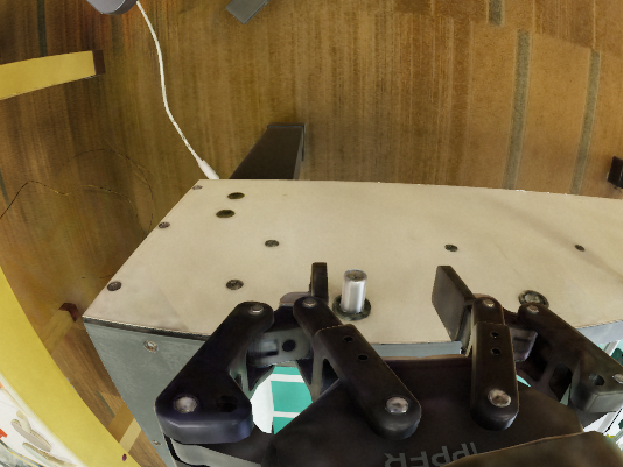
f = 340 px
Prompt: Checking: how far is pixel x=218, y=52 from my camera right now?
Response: 0.870 metres or so.

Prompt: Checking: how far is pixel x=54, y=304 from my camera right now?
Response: 1.404 metres or so.

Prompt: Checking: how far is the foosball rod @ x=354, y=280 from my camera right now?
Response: 0.217 metres or so.

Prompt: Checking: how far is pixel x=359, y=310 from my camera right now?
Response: 0.226 metres or so.

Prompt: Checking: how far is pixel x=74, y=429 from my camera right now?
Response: 0.653 metres or so.

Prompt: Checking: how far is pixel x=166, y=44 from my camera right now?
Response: 0.853 metres or so.

